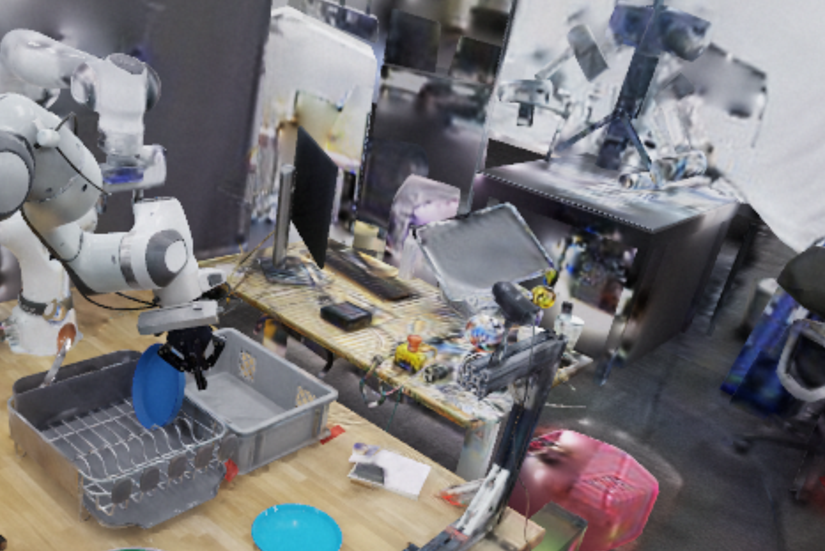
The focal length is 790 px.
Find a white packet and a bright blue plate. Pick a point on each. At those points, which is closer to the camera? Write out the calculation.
White packet: pixel (395, 473), depth ≈ 173.6 cm
Bright blue plate: pixel (273, 534), depth ≈ 152.5 cm
Comparison: 152.5 < 173.6
Closer to the camera: bright blue plate
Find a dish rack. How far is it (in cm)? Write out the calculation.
Position in the image: (151, 468)
Edge pixels: (37, 463), (226, 461)
Span in the image = √((226 − 37)² + (463 − 461)²) = 189 px
Physical span ≈ 36.1 cm
Distance from the camera = focal length × physical span ÷ span in the image = 790 × 36.1 ÷ 189 = 150.9 cm
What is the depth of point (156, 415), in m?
1.70
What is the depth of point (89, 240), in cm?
125.4
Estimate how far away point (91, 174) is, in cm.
103.9
